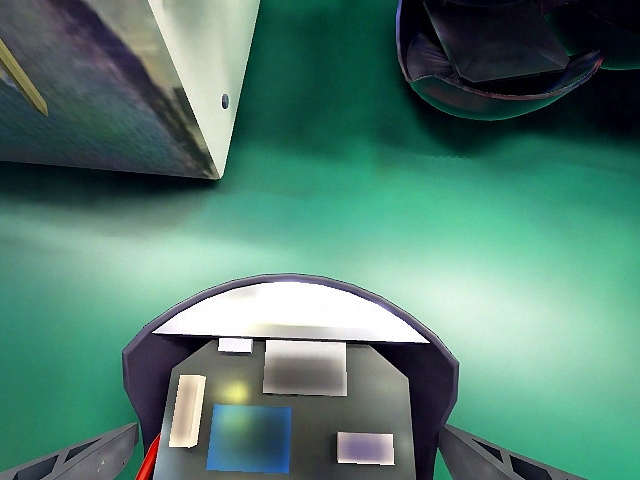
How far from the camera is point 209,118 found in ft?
0.379

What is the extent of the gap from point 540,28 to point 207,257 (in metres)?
0.158

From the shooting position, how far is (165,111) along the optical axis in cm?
10.2

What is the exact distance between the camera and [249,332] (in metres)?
0.072

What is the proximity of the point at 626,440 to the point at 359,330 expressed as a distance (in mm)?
110

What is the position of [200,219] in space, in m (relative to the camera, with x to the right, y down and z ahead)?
(-0.047, -0.008, 0.139)

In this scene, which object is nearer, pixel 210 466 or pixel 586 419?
pixel 210 466

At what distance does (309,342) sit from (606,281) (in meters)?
0.126

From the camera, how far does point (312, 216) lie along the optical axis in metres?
0.142

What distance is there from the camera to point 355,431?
0.226 ft

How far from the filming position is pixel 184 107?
10.0 cm

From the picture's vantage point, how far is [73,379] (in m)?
0.115

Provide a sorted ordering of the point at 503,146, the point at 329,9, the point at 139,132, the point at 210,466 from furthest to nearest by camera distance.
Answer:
the point at 329,9, the point at 503,146, the point at 139,132, the point at 210,466

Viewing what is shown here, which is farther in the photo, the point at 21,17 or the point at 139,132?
the point at 139,132

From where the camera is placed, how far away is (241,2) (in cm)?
13.8

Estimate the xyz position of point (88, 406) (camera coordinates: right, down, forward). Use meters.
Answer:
(-0.075, 0.054, 0.112)

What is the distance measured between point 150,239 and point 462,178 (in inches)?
5.02
